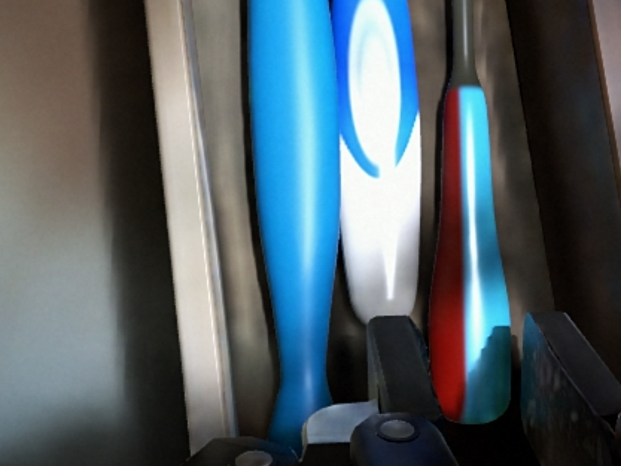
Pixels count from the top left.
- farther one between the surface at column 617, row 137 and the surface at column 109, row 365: the surface at column 109, row 365
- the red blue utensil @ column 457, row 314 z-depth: 17.6 centimeters
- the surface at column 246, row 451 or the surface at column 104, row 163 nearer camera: the surface at column 246, row 451
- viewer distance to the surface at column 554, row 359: 14.7 centimeters
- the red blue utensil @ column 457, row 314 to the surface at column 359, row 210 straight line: 2.6 centimeters
